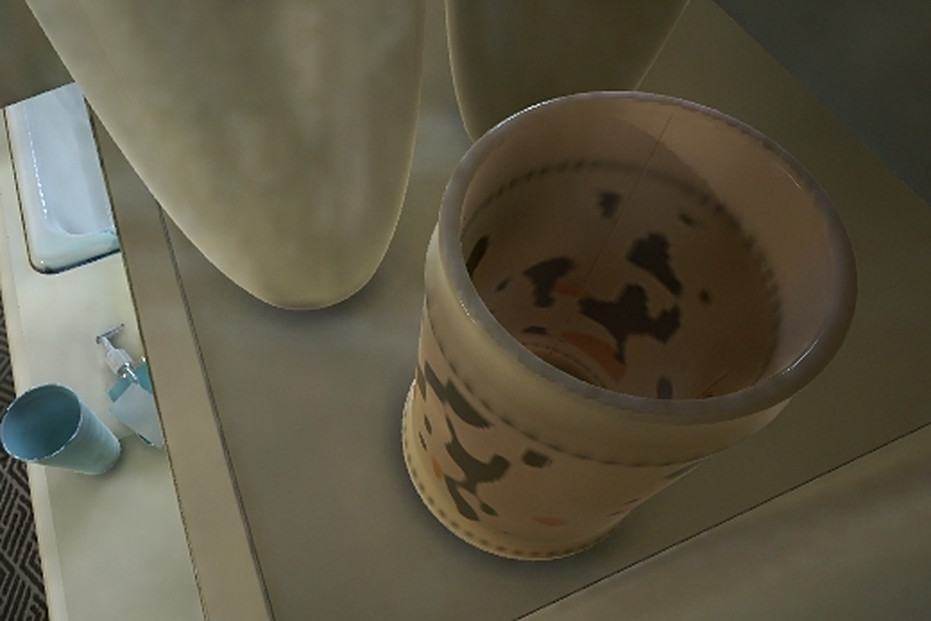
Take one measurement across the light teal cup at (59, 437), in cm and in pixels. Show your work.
Real span ≈ 8.7 cm
Edges: (54, 466), (70, 388)
Span in pixels = sqrt((70 - 54)^2 + (466 - 388)^2) = 80 px
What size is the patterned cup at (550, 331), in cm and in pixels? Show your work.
Real span ≈ 11.6 cm
Edges: (402, 435), (796, 159)
Span in pixels = sqrt((796 - 402)^2 + (435 - 159)^2) = 481 px
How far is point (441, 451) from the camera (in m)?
0.148
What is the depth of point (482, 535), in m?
0.176
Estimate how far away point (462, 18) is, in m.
0.200
